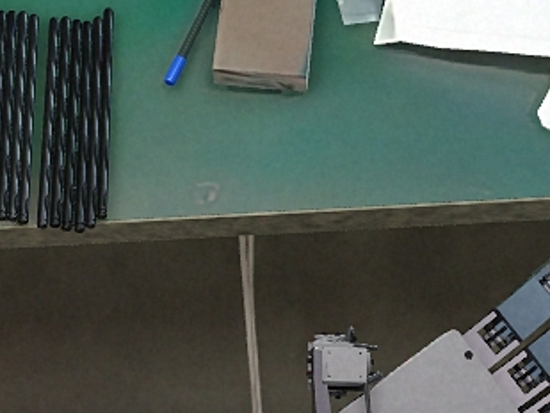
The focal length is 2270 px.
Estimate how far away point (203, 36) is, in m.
1.717
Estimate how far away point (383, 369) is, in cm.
230.7
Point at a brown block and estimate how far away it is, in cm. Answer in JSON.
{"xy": [267, 59], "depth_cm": 167.1}
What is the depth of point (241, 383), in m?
2.318
